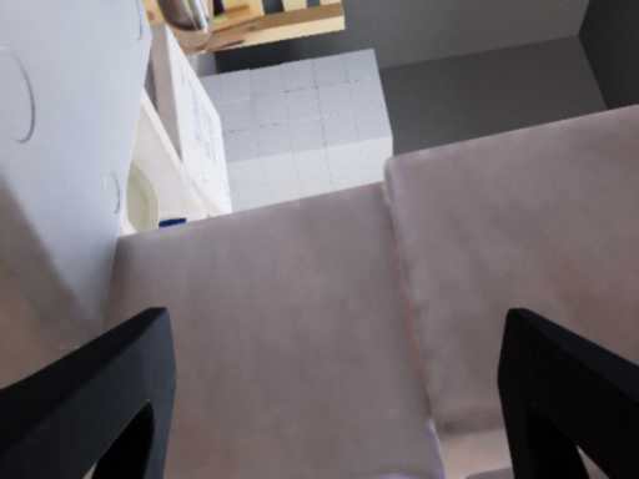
Could you check which is nearer to the camera, the surface at (x=157, y=420) or the surface at (x=215, y=378)?
Answer:
The surface at (x=157, y=420) is closest.
Let me know the depth of the surface at (x=382, y=268). (in cm) A rough figure will do.
Answer:
32 cm, roughly.
How far off is the surface at (x=176, y=463) from whoever took this picture? (in cm) A rough figure will do.
Answer:
29 cm or so.
Estimate how far from the lens the surface at (x=634, y=408) is. (in cm) A rough figure will do.
Answer:
Maybe 6 cm.
Not the pixel distance, the real one: how far is the surface at (x=634, y=408) from the surface at (x=210, y=472)? (in cm) A rough figure will do.
Answer:
roughly 25 cm
Estimate depth: the surface at (x=399, y=386). (in cm) A rough figure will do.
Answer:
Roughly 30 cm.
